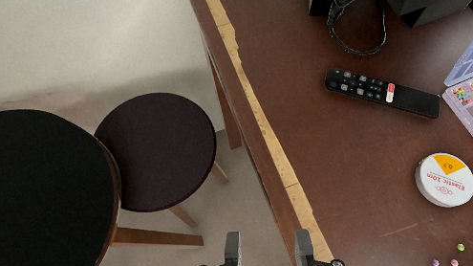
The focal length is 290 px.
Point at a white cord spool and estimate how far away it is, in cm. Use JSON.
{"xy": [451, 182], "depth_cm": 35.7}
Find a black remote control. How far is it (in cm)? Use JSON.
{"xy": [432, 104], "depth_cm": 39.6}
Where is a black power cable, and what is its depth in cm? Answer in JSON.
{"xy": [334, 12], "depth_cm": 41.3}
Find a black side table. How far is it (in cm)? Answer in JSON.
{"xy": [180, 151], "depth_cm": 65.1}
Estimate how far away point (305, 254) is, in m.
0.157
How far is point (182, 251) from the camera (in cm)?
105.1
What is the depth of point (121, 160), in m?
0.642
